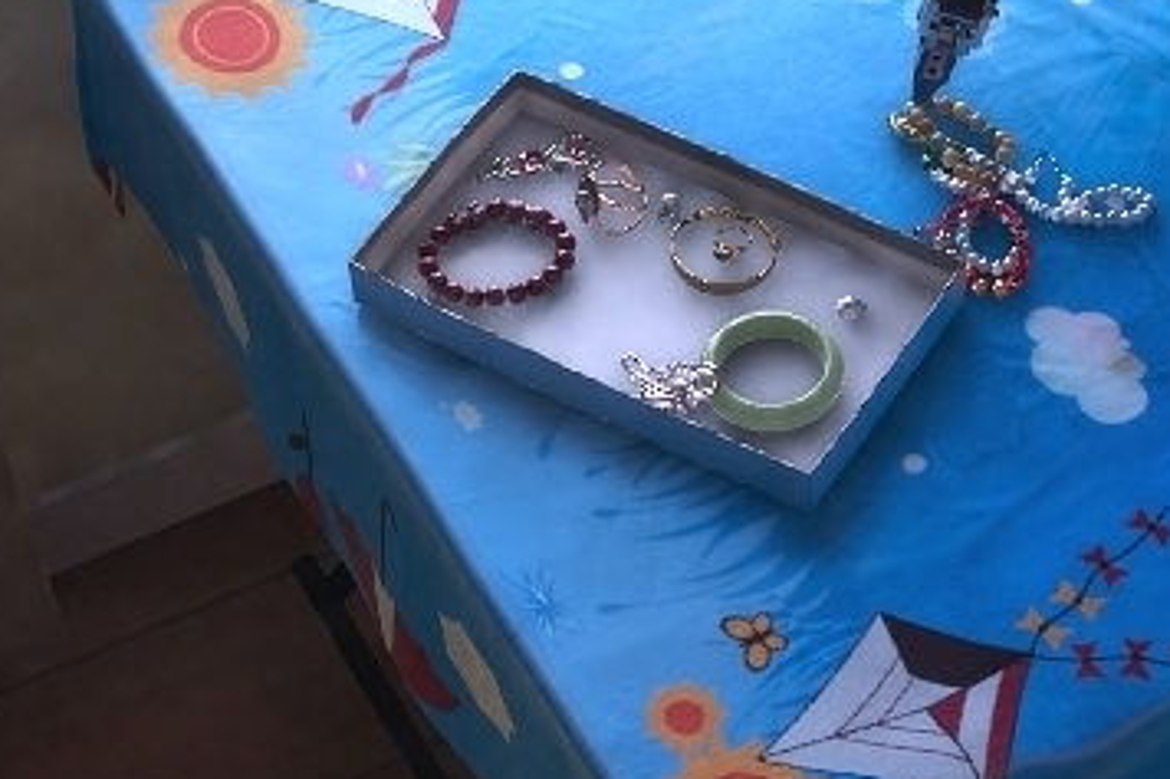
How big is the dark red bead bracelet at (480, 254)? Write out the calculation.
Physical size ≈ 8.8 cm
Endpoints: (417, 254), (571, 254)
Apparent size = 571 - 417 = 154 px
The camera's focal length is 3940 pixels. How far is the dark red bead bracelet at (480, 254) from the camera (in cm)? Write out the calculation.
Distance from the camera = focal length × physical size / apparent size = 3940 × 8.8 / 154 = 225.1 cm
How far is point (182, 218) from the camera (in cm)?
243.8
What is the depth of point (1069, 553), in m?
2.14
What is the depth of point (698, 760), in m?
2.05
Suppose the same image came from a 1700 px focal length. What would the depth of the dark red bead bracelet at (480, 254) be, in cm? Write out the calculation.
Distance from the camera = focal length × physical size / apparent size = 1700 × 8.8 / 154 = 97.1 cm
